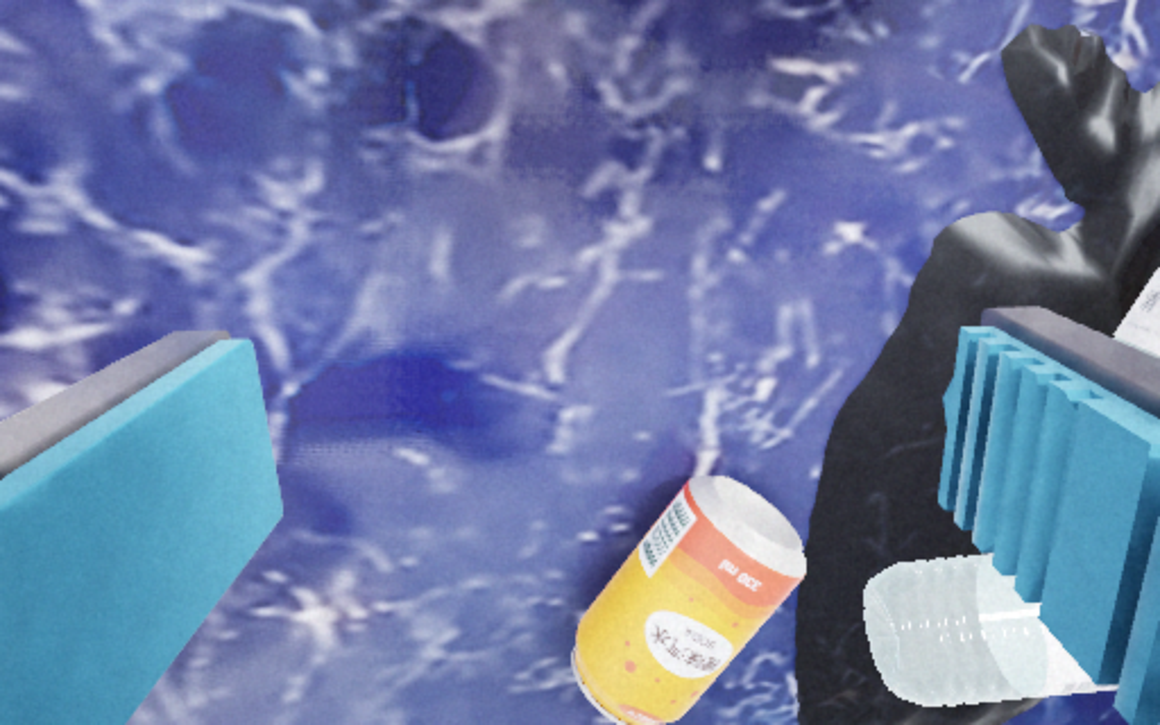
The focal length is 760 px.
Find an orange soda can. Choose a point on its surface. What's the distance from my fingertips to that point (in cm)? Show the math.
Where the fingertips would meet: pixel (603, 421), depth ≈ 8.3 cm
Orange soda can: pixel (710, 565), depth ≈ 32.3 cm
Ahead = object depth - fingertip depth = 32.3 - 8.3 = 24.0 cm
Right of the fingertips ≈ 5.3 cm
Down from the fingertips ≈ 8.0 cm
Distance = √(ahead² + right² + down²) = √(24.0² + 5.3² + 8.0²) = 25.8 cm
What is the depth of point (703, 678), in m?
0.342
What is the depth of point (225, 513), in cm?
7.4
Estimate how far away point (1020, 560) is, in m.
0.067
